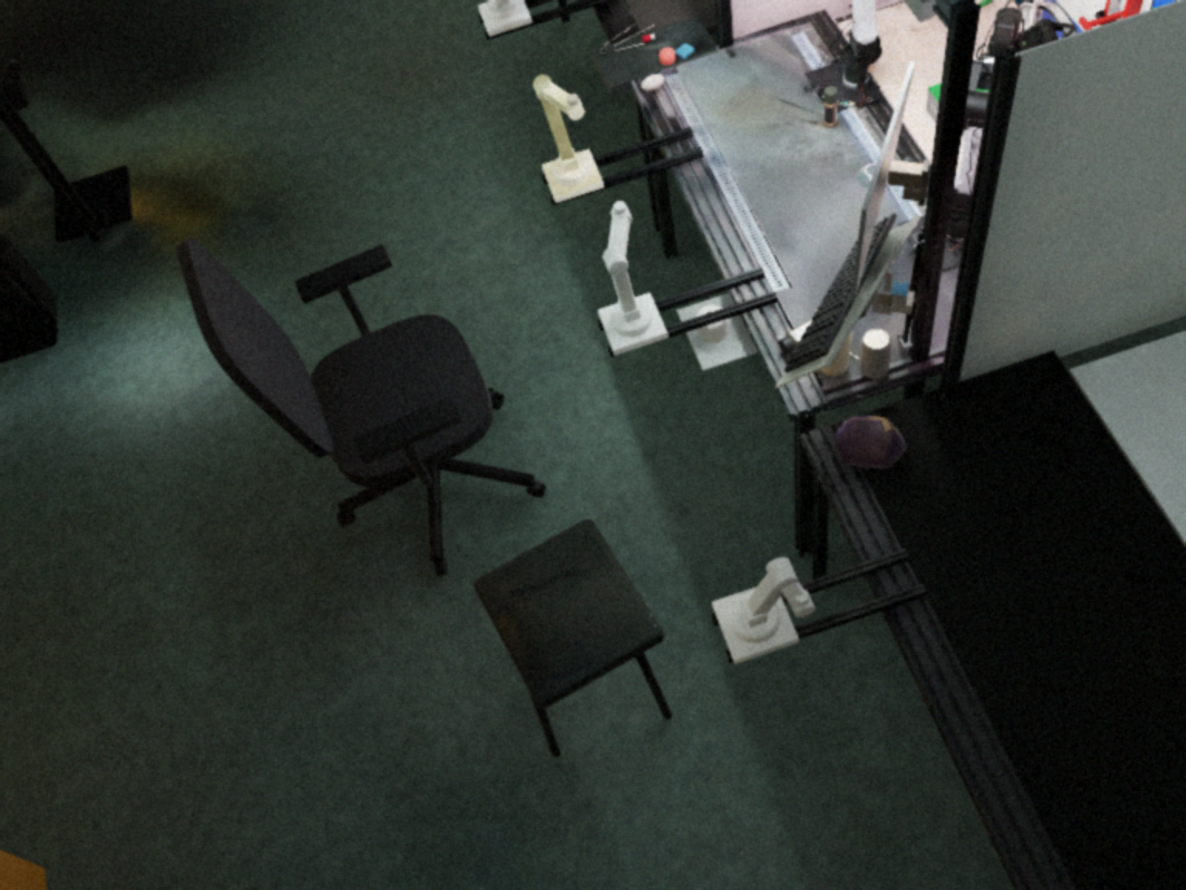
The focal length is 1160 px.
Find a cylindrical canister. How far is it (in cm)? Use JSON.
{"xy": [871, 353], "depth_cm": 253.0}
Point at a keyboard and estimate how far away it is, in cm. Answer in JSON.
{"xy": [823, 334], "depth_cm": 220.6}
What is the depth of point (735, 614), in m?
2.29
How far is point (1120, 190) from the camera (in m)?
2.19
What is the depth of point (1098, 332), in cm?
258.5
